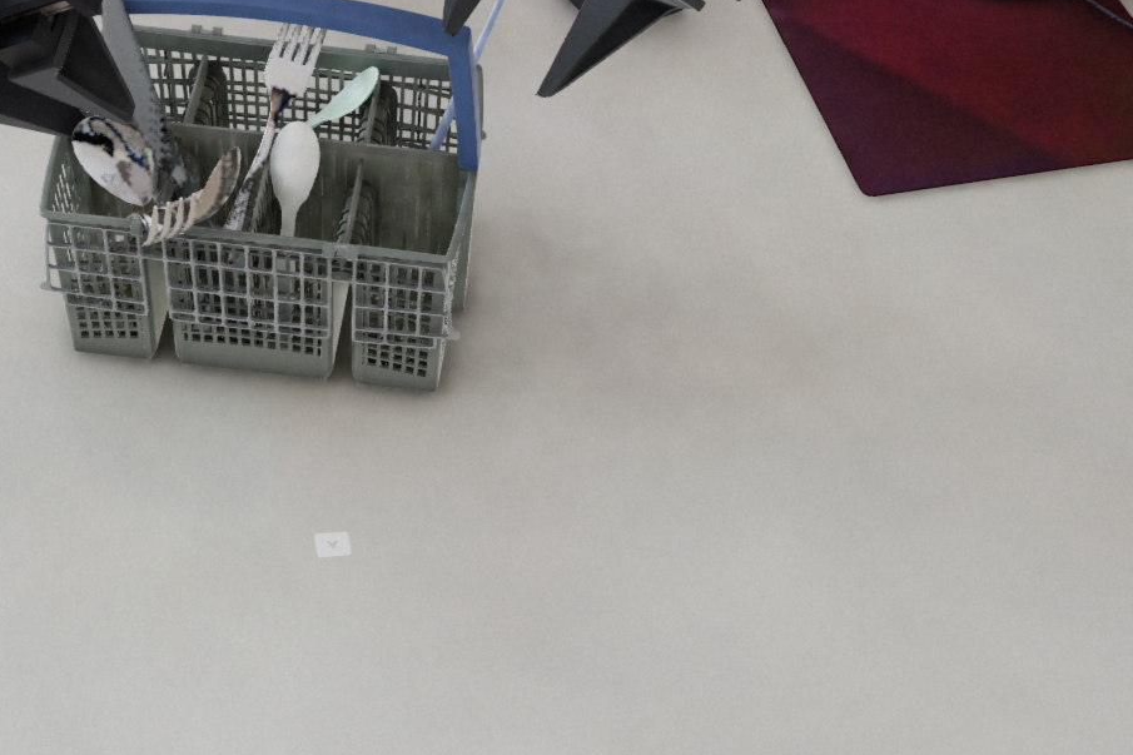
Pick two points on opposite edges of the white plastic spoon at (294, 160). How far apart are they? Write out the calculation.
Real span ≈ 5.7 cm
Endpoints: (294, 121), (294, 223)
Span in the image = 223 − 121 = 102 px
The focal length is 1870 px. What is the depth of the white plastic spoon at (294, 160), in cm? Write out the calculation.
Depth = focal length × real span ÷ span in the image = 1870 × 5.7 ÷ 102 = 104.5 cm
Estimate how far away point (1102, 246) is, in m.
1.16
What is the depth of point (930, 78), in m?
1.25
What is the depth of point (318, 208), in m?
1.05
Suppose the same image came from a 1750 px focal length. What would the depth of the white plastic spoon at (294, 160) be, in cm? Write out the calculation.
Depth = focal length × real span ÷ span in the image = 1750 × 5.7 ÷ 102 = 97.8 cm
